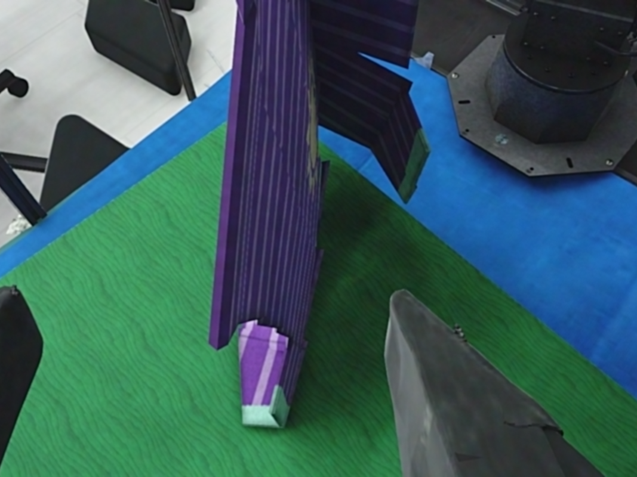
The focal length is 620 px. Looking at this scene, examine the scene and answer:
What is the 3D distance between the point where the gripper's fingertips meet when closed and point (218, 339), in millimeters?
37

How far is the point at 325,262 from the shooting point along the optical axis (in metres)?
0.525

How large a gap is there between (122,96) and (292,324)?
5.021 ft

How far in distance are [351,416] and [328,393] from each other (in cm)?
2.4

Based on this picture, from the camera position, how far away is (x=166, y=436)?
1.500ft

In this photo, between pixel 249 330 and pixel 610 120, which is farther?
pixel 610 120

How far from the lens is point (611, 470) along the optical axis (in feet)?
1.425

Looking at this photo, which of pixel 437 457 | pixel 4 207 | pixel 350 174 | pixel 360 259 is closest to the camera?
pixel 437 457

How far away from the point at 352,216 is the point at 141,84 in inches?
54.74

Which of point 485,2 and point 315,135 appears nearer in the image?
point 315,135

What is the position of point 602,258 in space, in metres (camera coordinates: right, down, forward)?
(0.280, 0.020, 0.610)

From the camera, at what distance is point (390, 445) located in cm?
44.8

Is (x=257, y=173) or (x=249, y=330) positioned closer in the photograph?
(x=257, y=173)

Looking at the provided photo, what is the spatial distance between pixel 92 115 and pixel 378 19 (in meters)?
1.497

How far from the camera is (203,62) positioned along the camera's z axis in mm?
1795

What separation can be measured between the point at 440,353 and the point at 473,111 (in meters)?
0.639

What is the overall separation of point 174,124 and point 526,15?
402mm

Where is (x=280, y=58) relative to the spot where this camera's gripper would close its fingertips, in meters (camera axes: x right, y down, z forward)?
(0.001, -0.082, 0.159)

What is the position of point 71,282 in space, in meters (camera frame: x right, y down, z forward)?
(-0.208, 0.037, 0.524)

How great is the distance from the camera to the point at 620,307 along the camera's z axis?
585 mm

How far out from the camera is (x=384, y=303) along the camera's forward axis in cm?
50.4

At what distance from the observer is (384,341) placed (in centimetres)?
48.8

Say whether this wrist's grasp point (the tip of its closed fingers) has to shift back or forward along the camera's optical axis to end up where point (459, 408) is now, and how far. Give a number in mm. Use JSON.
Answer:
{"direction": "back", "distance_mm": 28}

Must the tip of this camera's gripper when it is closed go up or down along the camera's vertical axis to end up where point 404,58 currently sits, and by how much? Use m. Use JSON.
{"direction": "up", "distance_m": 0.128}

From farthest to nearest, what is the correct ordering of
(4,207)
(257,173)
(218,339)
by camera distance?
(4,207)
(257,173)
(218,339)

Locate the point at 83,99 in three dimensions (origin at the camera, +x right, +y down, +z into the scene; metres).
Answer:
(-0.660, -0.391, 1.740)

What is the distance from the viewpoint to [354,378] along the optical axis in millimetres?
474
